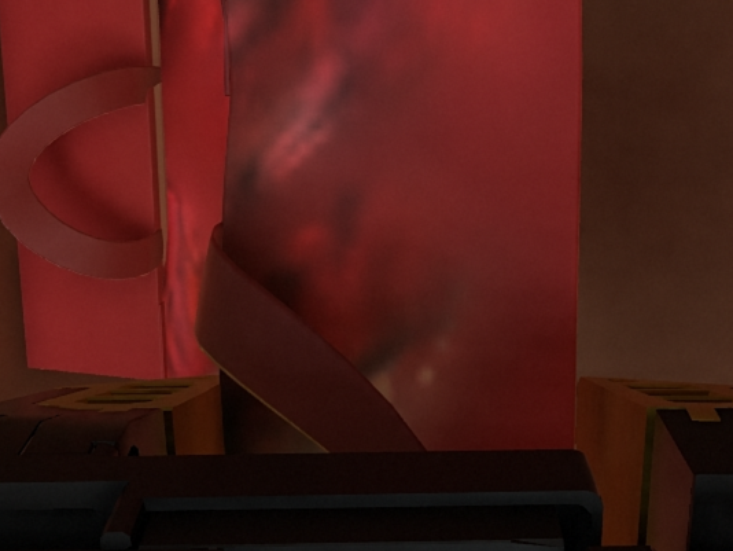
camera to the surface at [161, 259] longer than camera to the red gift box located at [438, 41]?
yes
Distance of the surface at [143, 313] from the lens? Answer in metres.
The surface at [143, 313] sits about 0.393 m away.
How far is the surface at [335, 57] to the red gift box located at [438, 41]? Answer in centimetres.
Straight line: 1.6 cm.
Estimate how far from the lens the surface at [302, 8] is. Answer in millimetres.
156 mm or so.
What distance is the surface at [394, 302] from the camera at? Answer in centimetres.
Estimated at 16.6 cm.
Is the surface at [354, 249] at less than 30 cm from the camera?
yes
